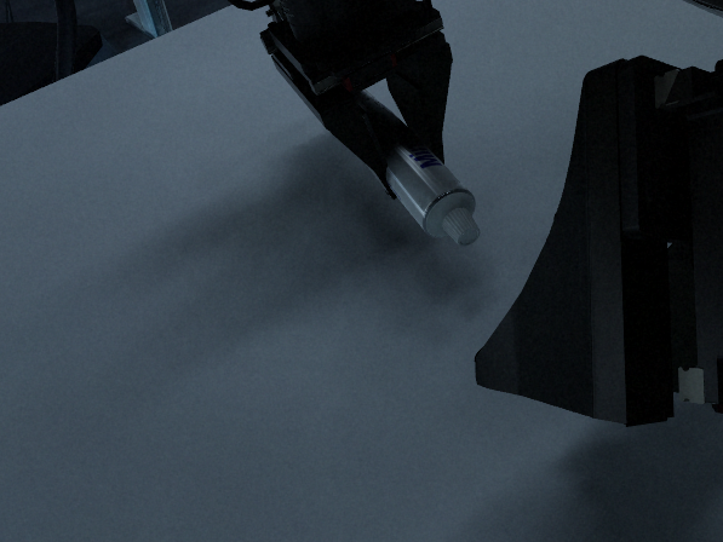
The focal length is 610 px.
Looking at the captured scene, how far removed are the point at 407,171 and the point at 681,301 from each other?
0.172 metres

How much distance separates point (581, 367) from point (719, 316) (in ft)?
0.125

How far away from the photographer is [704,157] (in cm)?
16.4

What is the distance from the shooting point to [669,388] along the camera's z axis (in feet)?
0.580

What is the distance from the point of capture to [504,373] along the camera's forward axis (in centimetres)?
22.8

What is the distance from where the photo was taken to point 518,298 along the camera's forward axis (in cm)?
22.1

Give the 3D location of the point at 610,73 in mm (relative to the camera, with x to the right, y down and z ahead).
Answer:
(69, -55, 172)

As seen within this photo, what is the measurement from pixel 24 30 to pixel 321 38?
4.457ft

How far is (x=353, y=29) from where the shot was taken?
337 mm

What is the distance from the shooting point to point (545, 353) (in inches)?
7.94

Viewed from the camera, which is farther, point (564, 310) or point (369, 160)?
point (369, 160)

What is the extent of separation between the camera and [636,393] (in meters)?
0.168

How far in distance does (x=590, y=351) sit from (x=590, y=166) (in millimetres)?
53

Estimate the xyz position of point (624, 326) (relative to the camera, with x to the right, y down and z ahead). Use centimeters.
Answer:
(7.0, 1.5, 16.7)

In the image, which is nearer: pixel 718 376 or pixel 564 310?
pixel 718 376

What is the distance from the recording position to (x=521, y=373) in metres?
0.219

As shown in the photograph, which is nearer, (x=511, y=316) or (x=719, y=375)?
(x=719, y=375)

